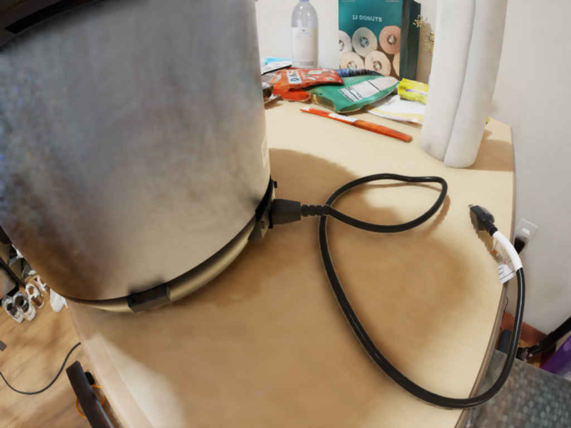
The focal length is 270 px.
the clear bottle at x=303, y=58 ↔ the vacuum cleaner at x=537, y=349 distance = 51.1 inches
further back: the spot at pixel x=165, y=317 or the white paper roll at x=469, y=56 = the white paper roll at x=469, y=56
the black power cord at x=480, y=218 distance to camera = 8.7 inches
